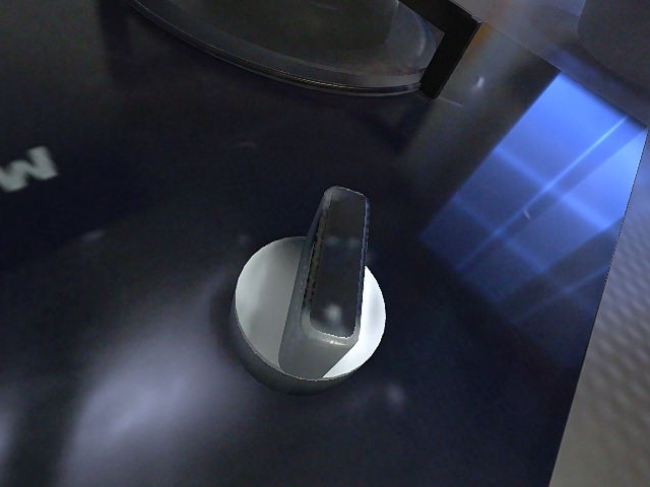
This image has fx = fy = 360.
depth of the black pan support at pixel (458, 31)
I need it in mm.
Approximately 165 mm
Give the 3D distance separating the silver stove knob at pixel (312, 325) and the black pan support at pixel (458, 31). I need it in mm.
Approximately 167 mm
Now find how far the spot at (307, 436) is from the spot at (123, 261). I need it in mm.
Approximately 62 mm
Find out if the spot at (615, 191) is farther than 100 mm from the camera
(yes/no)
Yes
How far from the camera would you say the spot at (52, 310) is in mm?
Approximately 80 mm
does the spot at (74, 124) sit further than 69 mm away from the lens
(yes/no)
Yes
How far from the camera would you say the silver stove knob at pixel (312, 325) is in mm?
Approximately 59 mm
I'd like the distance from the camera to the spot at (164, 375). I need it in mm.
Approximately 79 mm
